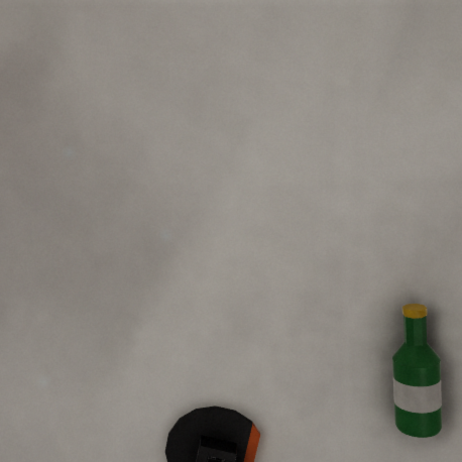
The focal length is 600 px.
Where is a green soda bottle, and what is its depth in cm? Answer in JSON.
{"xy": [412, 400], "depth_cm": 29.5}
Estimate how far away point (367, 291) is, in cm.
30.7
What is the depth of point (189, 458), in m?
0.339
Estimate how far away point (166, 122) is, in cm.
30.2
